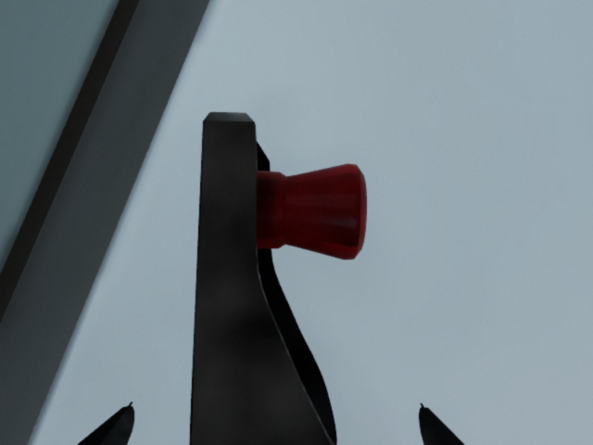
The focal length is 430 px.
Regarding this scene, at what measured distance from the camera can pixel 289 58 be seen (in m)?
0.15

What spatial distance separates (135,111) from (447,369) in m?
0.18

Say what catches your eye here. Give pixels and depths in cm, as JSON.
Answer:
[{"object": "grey hand plane", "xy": [249, 388], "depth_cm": 9.3}]

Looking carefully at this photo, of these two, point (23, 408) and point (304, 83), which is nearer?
point (304, 83)

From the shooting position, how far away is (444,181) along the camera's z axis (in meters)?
0.15

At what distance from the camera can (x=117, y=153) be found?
21.2 cm

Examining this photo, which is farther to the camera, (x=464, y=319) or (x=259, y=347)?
(x=464, y=319)

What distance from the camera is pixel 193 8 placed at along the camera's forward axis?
230 millimetres

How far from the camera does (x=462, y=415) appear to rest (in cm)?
14.9

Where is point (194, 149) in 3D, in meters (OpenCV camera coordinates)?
(-0.037, -0.026, 0.152)

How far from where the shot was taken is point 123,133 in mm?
210

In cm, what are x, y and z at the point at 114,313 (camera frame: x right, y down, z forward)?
(-6.4, 3.2, 15.0)

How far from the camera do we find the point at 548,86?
15.4 centimetres

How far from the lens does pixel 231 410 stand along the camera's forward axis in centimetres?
9.3

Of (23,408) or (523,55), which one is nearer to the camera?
(523,55)

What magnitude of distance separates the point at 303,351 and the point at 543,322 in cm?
8.5

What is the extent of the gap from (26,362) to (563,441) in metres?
0.23

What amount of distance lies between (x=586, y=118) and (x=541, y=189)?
31mm
